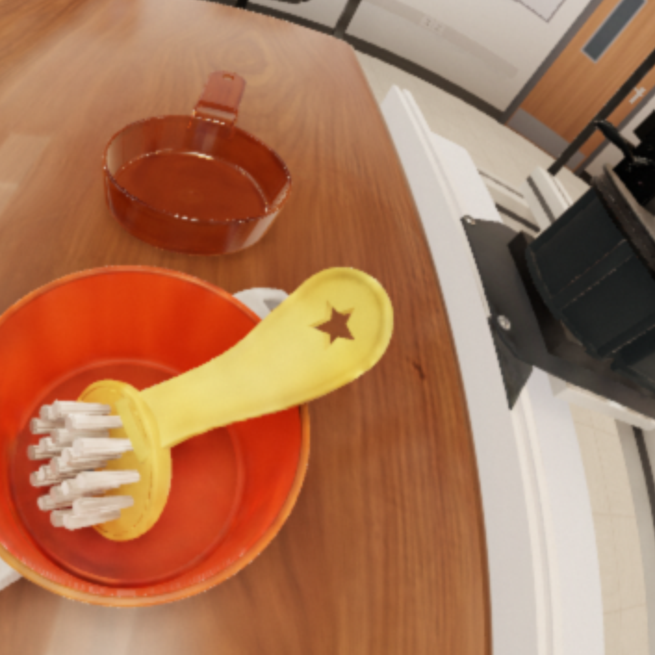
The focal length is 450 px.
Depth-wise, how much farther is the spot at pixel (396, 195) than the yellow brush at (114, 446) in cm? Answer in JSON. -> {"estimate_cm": 19.2}
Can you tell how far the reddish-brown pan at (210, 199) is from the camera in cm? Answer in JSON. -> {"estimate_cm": 20.2}
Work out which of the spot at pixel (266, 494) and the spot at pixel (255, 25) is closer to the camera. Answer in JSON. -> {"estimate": "spot at pixel (266, 494)"}
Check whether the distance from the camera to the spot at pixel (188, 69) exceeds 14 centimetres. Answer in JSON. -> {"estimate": true}
